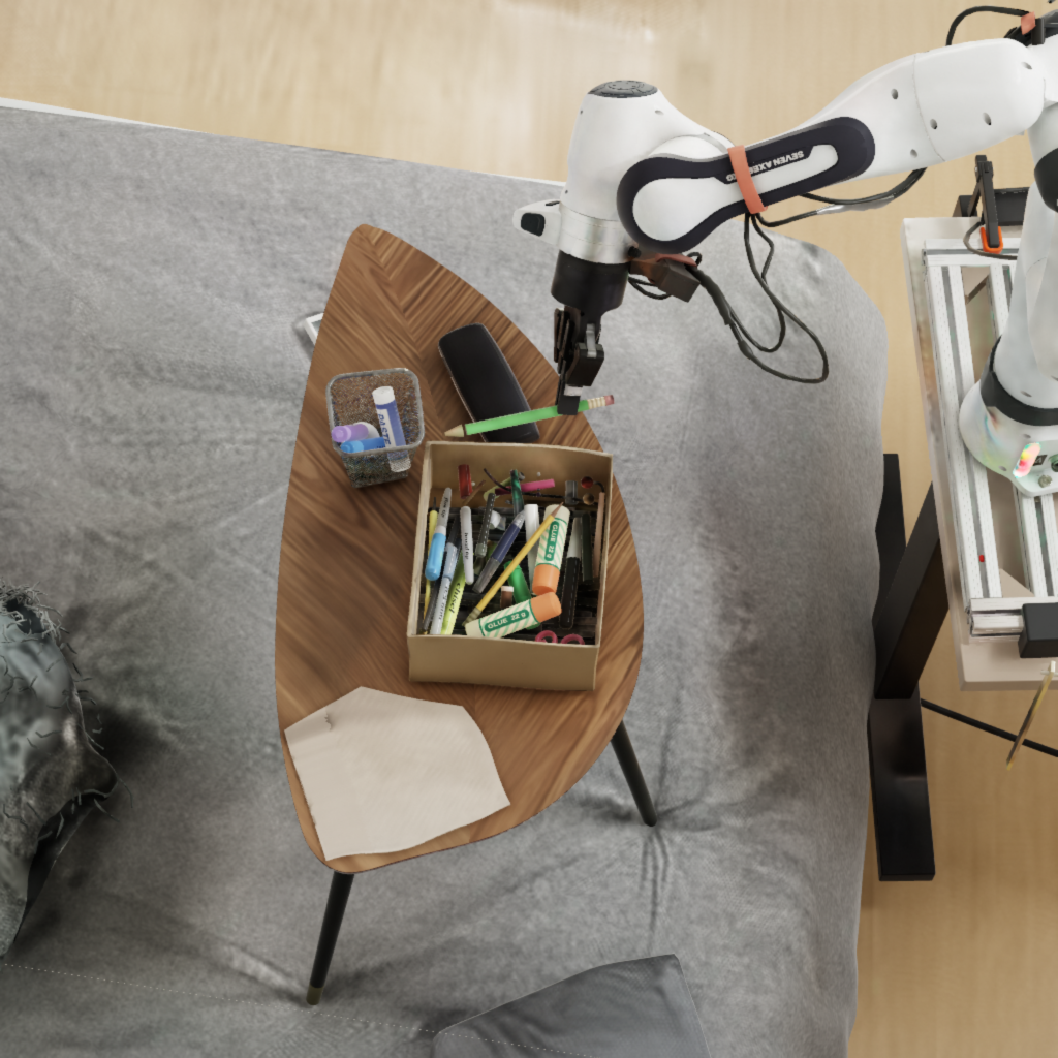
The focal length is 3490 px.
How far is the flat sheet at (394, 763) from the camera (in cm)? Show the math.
Actual span ≈ 19.6 cm
Endpoints: (307, 797), (480, 730)
Span in pixels = √((480 − 307)² + (797 − 730)²) = 186 px
Depth = focal length × actual span / span in pixels = 3490 × 19.6 / 186 = 367.8 cm
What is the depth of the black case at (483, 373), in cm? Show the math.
Actual span ≈ 6.4 cm
Endpoints: (455, 388), (507, 362)
Span in pixels = √((507 − 455)² + (388 − 362)²) = 58 px
Depth = focal length × actual span / span in pixels = 3490 × 6.4 / 58 = 385.1 cm
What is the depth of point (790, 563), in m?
4.359
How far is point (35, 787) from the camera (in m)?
4.062
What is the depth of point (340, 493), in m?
3.806
